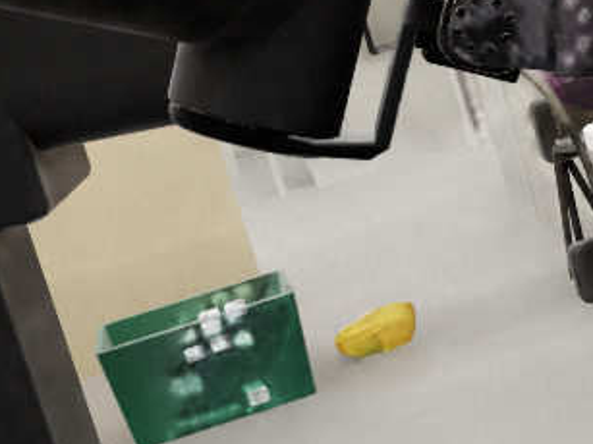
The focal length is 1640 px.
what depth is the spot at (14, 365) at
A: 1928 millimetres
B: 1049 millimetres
B
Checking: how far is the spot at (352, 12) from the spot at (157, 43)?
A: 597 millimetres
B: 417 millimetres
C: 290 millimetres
C
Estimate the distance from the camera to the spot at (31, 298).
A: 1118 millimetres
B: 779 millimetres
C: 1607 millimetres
A
